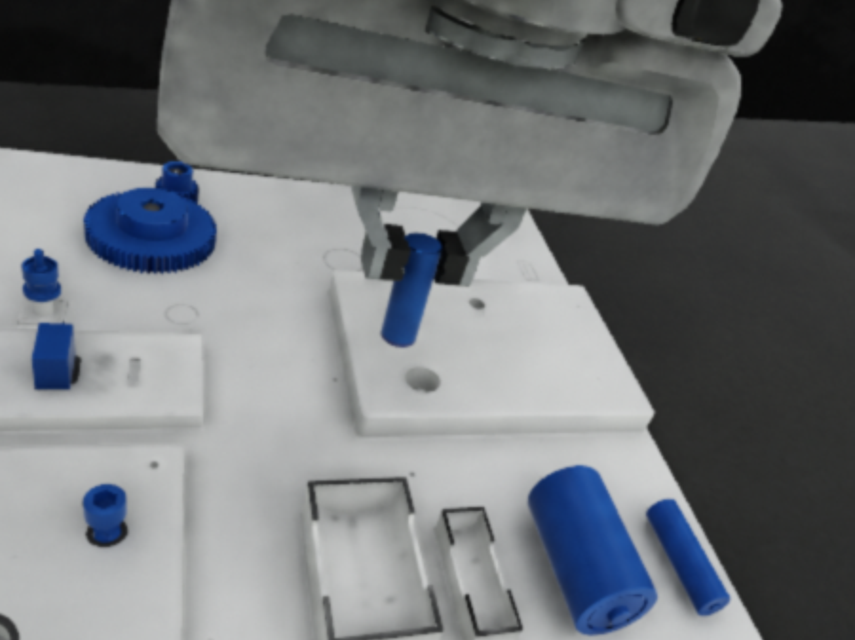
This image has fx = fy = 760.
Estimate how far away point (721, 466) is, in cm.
40.5
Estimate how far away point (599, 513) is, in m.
0.299
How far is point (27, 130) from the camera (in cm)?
45.7
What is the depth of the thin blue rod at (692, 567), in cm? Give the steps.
Real size ≈ 5.1 cm
Endpoints: (657, 503), (717, 611)
Size in pixels = √((717 - 657)² + (611 - 503)²) = 124 px
Depth = focal length × real size / size in pixels = 760 × 5.1 / 124 = 31.3 cm
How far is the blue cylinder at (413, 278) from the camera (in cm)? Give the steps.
Real size ≈ 5.3 cm
Endpoints: (395, 347), (426, 233)
Size in pixels = √((426 - 395)² + (347 - 233)²) = 118 px
Depth = focal length × real size / size in pixels = 760 × 5.3 / 118 = 34.1 cm
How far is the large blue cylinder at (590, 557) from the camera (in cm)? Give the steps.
Real size ≈ 6.4 cm
Endpoints: (551, 473), (623, 626)
Size in pixels = √((623 - 551)² + (626 - 473)²) = 169 px
Depth = focal length × real size / size in pixels = 760 × 6.4 / 169 = 28.8 cm
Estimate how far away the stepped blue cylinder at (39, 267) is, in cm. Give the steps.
Real size ≈ 2.3 cm
Endpoints: (38, 248), (42, 301)
Size in pixels = √((42 - 38)² + (301 - 248)²) = 53 px
Depth = focal length × real size / size in pixels = 760 × 2.3 / 53 = 33.0 cm
